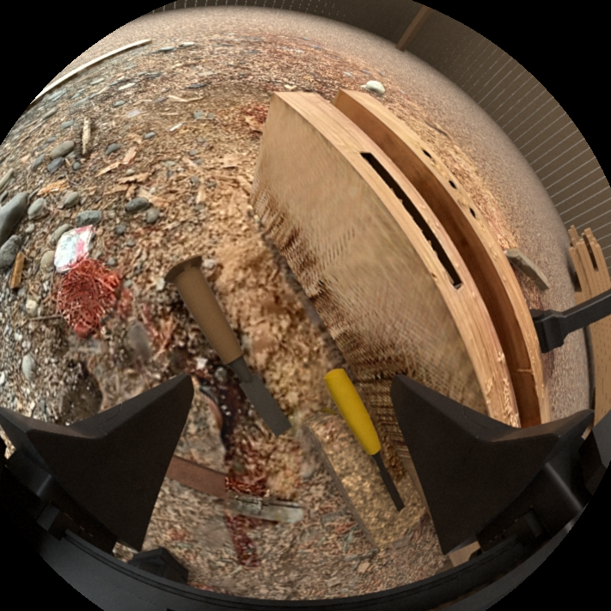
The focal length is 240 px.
### How far left or right of the fingertips is the wide chisel at (187,286)? A rough figure will do. Don't use digits.
eleven centimetres to the left

### Vertical misalignment, gripper frame, to the reddish-brown wood scrap at (241,487): how much and which way? A rough figure will do. Don't use digits.
twenty centimetres down

### Vertically, in the gripper's view, how far is the narrow chisel at (343,399) from the jaws' center line? A rough figure will do. Don't use digits.
nine centimetres down

### Lateral shift needed to align the end effector with the reddish-brown wood scrap at (241,487)? A rough figure will do. Don't use digits.
six centimetres to the left

